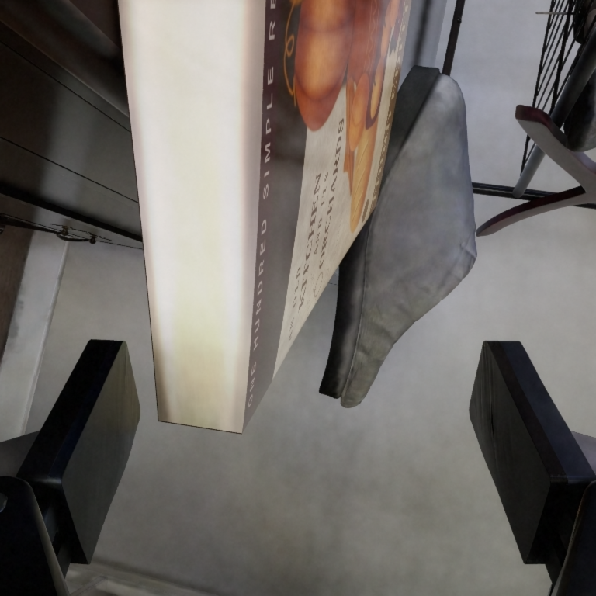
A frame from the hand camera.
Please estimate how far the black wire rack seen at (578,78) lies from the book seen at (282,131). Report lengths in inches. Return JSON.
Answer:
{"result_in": 15.0}
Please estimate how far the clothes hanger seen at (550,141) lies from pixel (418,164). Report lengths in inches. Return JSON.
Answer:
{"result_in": 8.8}
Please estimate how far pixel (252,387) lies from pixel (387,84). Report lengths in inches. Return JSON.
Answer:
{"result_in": 6.6}
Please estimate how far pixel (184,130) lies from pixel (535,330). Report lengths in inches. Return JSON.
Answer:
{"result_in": 39.1}
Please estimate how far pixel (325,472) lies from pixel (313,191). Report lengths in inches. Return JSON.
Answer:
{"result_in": 37.5}
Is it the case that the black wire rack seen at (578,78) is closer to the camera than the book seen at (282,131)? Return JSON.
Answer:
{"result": false}
